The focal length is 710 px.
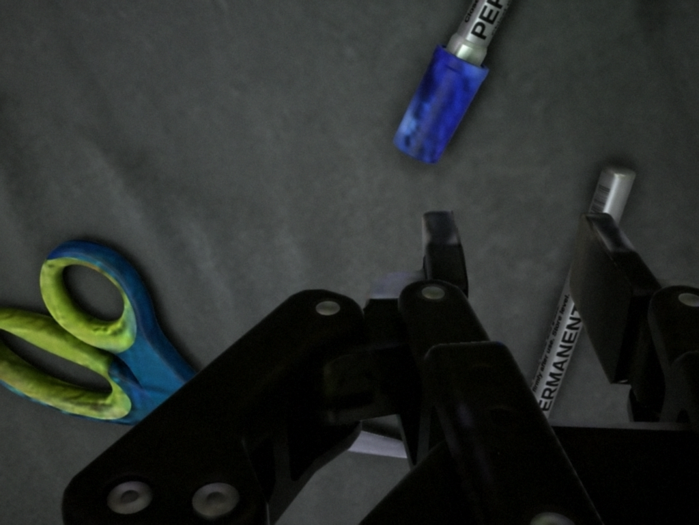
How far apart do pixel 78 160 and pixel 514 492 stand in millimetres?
246

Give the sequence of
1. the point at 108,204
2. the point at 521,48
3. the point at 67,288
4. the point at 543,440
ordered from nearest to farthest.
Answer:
the point at 543,440
the point at 521,48
the point at 108,204
the point at 67,288

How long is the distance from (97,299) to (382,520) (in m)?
0.251

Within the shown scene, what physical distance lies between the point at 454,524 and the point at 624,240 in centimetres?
8.9

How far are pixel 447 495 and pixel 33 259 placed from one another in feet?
0.865

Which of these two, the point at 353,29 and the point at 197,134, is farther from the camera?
the point at 197,134

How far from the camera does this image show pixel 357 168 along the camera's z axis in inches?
10.29

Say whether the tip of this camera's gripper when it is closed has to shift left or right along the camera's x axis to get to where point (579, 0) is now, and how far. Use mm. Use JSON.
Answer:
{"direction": "right", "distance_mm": 34}

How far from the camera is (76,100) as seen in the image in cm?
26.7

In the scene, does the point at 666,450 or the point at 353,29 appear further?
the point at 353,29

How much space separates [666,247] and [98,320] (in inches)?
9.07

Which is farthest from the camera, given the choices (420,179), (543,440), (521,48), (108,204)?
(108,204)

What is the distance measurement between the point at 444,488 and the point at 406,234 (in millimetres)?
189

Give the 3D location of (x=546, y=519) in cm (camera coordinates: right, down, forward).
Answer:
(2.0, 2.6, 7.2)

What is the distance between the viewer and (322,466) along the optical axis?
12.2 cm

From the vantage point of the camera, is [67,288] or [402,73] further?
[67,288]

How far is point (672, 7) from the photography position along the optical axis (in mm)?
223

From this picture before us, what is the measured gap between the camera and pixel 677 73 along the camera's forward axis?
0.229m

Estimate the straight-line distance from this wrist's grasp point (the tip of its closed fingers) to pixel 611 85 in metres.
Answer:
0.099

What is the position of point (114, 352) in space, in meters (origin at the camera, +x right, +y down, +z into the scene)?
(-0.100, 0.038, 0.301)

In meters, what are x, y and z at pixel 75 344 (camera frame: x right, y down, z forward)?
(-0.117, 0.035, 0.302)

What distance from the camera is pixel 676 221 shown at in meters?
0.251

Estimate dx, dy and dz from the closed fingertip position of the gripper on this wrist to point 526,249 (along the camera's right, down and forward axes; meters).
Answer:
(0.028, -0.002, 0.097)

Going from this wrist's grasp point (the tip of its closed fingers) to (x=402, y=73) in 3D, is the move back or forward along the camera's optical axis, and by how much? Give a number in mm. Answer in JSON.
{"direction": "forward", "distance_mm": 75}

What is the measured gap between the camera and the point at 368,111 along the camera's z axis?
252 mm

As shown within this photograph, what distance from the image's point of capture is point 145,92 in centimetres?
26.1

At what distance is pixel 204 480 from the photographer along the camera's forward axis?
3.30 inches
